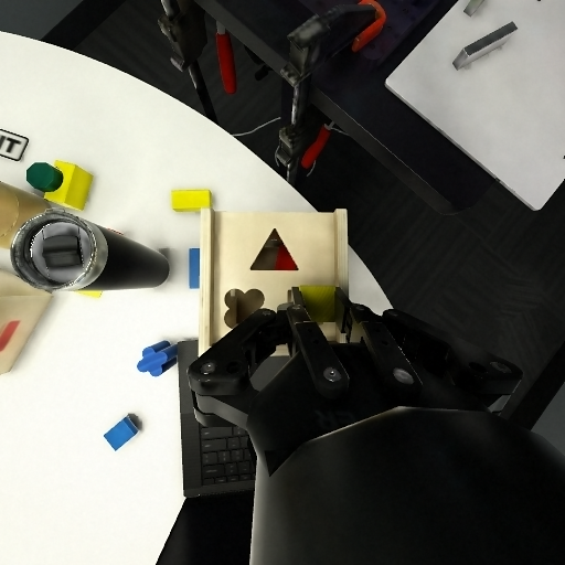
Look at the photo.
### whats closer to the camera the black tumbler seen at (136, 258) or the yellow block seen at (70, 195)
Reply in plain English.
Of the two, the black tumbler seen at (136, 258) and the yellow block seen at (70, 195), the one nearest the camera is the black tumbler.

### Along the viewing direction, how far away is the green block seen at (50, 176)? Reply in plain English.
The green block seen at (50, 176) sits 281 millimetres from the camera.

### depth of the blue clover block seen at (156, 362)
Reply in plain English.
From the viewpoint of this photo, the blue clover block seen at (156, 362) is 273 millimetres away.

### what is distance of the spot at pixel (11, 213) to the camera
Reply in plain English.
The spot at pixel (11, 213) is at a depth of 265 millimetres.

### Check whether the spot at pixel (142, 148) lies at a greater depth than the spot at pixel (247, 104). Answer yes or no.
no

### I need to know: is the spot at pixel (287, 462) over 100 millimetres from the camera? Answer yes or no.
no

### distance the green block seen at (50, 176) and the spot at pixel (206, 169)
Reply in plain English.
The straight-line distance between the green block seen at (50, 176) and the spot at pixel (206, 169) is 213 millimetres.

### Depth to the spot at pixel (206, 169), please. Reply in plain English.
Along the camera's viewing axis, the spot at pixel (206, 169) is 333 millimetres out.

